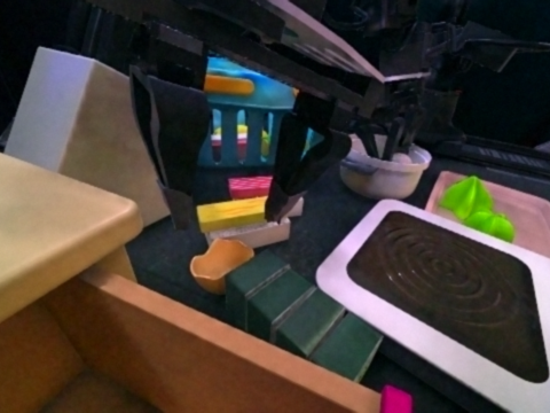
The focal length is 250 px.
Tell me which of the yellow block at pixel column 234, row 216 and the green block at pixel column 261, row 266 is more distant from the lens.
That's the yellow block.
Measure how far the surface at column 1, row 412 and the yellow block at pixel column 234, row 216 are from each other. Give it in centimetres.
Straight line: 14.2 cm.
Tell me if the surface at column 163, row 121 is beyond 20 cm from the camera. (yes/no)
No
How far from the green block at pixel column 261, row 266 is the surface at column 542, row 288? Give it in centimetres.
19.7 cm
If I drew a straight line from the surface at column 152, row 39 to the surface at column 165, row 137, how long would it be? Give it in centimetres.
Just about 3.1 cm.
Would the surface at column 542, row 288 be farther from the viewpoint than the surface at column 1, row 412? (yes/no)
Yes
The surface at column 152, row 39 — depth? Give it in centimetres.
Roughly 8.8 cm from the viewpoint.
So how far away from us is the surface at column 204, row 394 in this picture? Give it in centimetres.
Depth: 8.2 cm.
